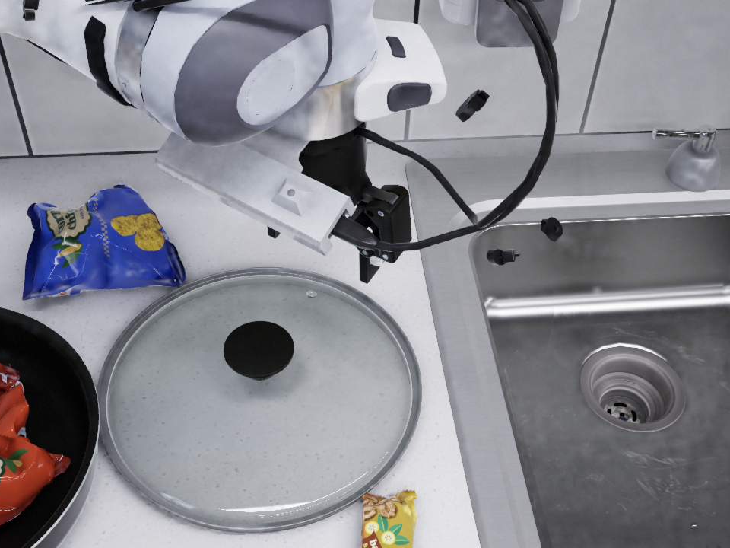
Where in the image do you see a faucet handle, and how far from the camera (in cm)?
[700,140], 102.7 cm

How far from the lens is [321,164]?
0.675 meters

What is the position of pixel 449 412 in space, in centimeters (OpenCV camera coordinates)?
(7.3, 12.0, 85.0)

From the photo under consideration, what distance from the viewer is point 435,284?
0.946 m

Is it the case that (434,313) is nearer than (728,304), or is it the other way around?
(434,313)

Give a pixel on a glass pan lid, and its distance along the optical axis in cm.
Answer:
(224, 416), 79.7 cm

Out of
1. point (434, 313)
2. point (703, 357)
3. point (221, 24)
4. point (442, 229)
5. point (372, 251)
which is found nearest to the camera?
point (221, 24)

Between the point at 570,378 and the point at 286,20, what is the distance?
634 mm

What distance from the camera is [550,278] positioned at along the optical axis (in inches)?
42.59

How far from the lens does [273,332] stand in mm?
820

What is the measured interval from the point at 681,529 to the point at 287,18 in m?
0.646

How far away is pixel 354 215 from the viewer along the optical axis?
74.3 centimetres

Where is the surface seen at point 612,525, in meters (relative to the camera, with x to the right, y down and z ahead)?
(0.234, 0.237, 0.921)

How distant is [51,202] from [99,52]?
0.520 meters

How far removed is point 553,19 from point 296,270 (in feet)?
1.082

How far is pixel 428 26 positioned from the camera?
99.1 centimetres

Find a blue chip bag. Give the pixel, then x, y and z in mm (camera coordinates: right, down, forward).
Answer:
(115, 227), at (-230, -43, 910)

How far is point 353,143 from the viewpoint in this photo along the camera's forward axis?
0.673 m

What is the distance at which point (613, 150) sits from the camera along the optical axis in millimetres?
1103

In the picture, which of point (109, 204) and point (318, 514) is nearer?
point (318, 514)
